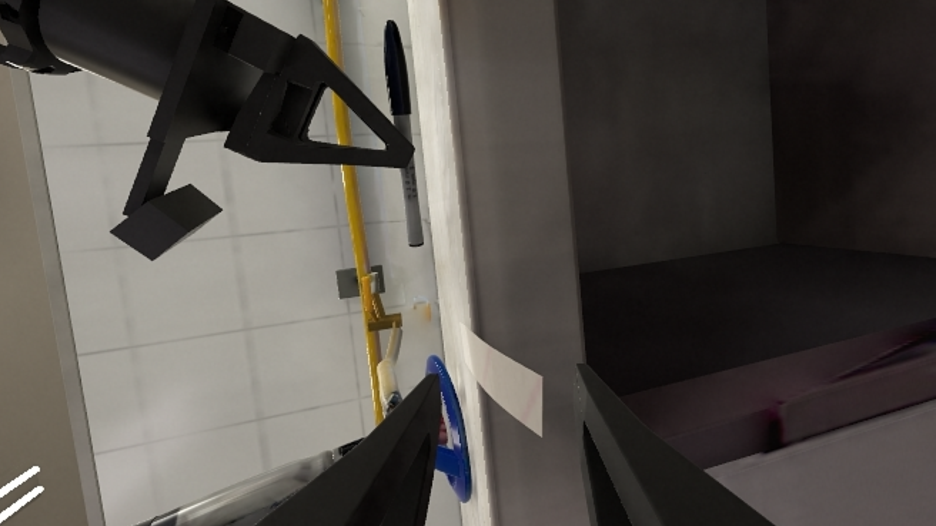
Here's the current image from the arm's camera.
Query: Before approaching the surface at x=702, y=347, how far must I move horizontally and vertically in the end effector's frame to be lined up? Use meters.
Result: 0.188 m to the right, then 0.168 m down
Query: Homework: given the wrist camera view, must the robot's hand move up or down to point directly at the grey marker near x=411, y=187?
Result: Up
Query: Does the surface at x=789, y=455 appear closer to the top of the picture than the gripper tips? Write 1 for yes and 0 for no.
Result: 0
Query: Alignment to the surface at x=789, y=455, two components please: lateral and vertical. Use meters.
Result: 0.146 m to the right, then 0.103 m down
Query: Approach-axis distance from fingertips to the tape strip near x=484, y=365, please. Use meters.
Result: 0.015 m
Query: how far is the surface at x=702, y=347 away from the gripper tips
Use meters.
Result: 0.331 m
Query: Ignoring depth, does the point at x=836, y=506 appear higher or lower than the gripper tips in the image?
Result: Lower
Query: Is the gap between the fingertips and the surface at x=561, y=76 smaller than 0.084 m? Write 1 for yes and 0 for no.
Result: 0
